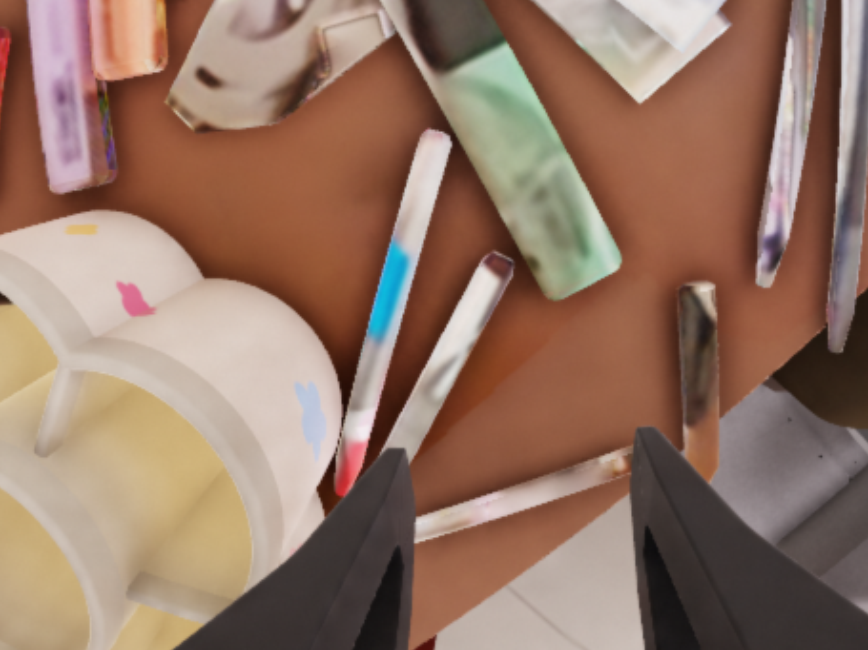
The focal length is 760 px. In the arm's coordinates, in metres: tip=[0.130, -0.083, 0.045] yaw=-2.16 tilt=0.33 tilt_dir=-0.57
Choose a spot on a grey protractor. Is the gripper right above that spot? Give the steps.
Grey protractor: at (264, 25)
Spot straight below the gripper: (524, 291)
Error right in the picture ≈ -0.073 m
Error up in the picture ≈ 0.085 m
Picture right, in the arm's axes = (cos(yaw), sin(yaw)) = (cos(-2.16), sin(-2.16)) = (-0.556, -0.831)
Picture up, in the arm's axes = (-sin(yaw), cos(yaw)) = (0.831, -0.556)
Move = error right × picture right + error up × picture up = -0.073 × (-0.556, -0.831) + 0.085 × (0.831, -0.556) = (0.111, 0.013) m
Target = tip + move = (0.130, -0.083) + (0.111, 0.013) = (0.241, -0.070) m
Length of the move = √(0.111² + 0.013²) = 0.112 m
Lined up (within 0.02 m)? 0.112 ≥ 0.02, so no
